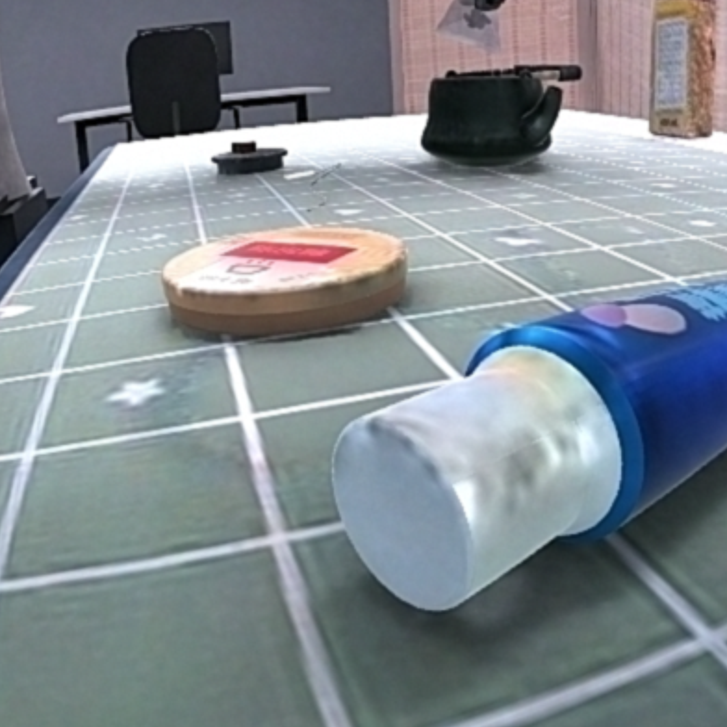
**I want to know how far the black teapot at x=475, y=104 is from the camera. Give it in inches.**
Relative to the camera, the black teapot at x=475, y=104 sits at a depth of 18.5 inches.

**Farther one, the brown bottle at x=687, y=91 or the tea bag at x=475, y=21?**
Of the brown bottle at x=687, y=91 and the tea bag at x=475, y=21, the one sitting further away is the brown bottle.

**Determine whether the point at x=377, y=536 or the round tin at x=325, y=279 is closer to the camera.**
Of the point at x=377, y=536 and the round tin at x=325, y=279, the camera is closer to the point at x=377, y=536.

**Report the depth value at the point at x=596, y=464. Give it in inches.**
The point at x=596, y=464 lies at roughly 3.7 inches from the camera.

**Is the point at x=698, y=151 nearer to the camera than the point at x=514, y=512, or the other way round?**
Between the point at x=514, y=512 and the point at x=698, y=151, the lens is nearest to the point at x=514, y=512.

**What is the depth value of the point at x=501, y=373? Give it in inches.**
The distance from the camera to the point at x=501, y=373 is 4.0 inches.

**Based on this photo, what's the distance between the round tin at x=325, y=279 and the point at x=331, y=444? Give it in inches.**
The point at x=331, y=444 lies at a distance from the round tin at x=325, y=279 of about 2.8 inches.

